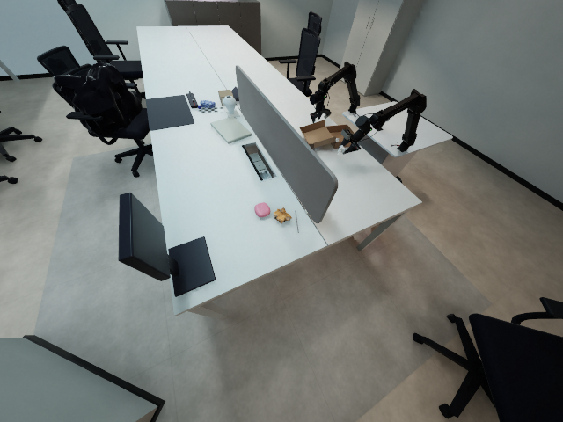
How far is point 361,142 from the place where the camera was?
175.0 centimetres

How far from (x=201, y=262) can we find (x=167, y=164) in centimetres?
71.3

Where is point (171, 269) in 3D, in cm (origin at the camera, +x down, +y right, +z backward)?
(22.6, -42.2, -68.5)

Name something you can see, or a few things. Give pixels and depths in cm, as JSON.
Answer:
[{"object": "desk mat", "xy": [167, 116], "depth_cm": 140.7}, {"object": "flat rectangular slab", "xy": [224, 127], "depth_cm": 134.5}, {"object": "chair", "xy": [521, 392], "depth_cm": 81.0}]

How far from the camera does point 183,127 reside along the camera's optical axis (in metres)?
1.349

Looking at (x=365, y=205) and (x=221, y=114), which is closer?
(x=365, y=205)

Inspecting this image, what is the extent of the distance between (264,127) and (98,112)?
143.6cm

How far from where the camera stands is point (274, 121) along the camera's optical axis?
964 millimetres

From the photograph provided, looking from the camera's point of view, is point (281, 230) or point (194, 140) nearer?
point (281, 230)

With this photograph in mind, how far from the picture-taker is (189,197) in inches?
38.79

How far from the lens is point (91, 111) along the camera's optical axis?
141.7 centimetres

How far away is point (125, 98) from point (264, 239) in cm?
201.7

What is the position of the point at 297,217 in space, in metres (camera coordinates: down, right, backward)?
(0.036, 0.088, -0.961)

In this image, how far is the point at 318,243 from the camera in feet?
2.902

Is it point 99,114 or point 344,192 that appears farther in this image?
point 99,114

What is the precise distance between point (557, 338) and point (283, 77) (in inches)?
111.37

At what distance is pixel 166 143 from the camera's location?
122.6 cm

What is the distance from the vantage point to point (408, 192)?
3.707 feet
